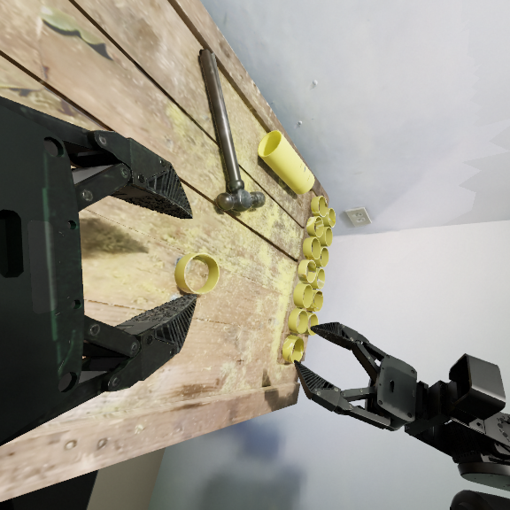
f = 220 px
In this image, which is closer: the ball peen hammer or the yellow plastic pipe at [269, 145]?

ball peen hammer

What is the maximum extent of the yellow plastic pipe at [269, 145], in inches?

4.5

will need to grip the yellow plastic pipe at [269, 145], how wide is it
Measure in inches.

2.0

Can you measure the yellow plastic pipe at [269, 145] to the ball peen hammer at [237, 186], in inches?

5.4

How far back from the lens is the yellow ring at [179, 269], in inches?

10.2

